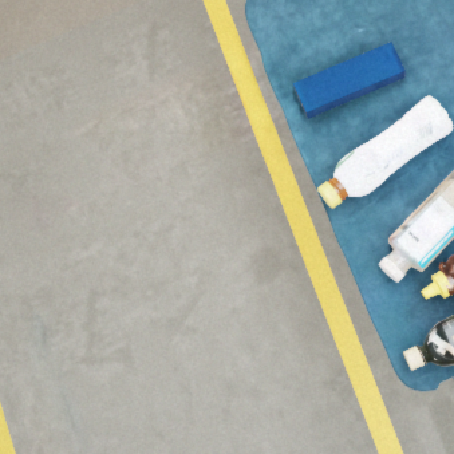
Query: How far is the dark blue box located at column 379, row 66 from me, looking through this camera? Use a full sentence.
Result: Looking through the camera, the dark blue box located at column 379, row 66 is about 1.71 meters away.
Query: For a two-finger grasp, how wide is the dark blue box located at column 379, row 66? Use a full sentence.
Result: The dark blue box located at column 379, row 66 is approximately 0.06 meters in width.
Query: how wide would u say the white bottle located at column 378, row 158 is
Use a full sentence.
Result: The true width of the white bottle located at column 378, row 158 is 0.06 meters.
Query: Next: overall length of the white bottle located at column 378, row 158. Use a full sentence.
Result: Measured along its longest side, the white bottle located at column 378, row 158 is about 0.20 meters.
